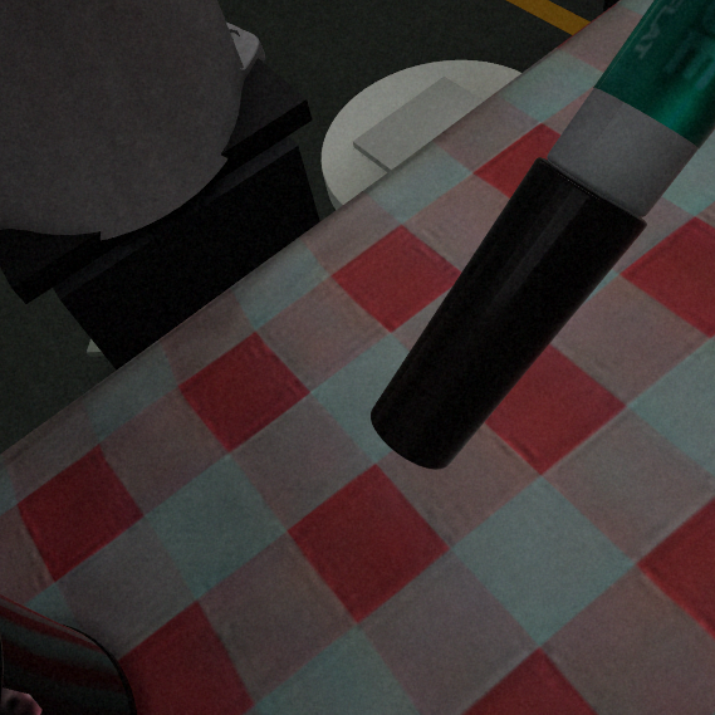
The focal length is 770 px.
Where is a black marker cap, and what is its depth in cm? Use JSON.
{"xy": [453, 380], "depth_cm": 10.7}
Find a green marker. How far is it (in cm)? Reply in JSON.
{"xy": [606, 156], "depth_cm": 9.3}
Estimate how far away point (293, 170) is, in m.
0.397
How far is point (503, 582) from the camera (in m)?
0.252
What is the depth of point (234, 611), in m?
0.269
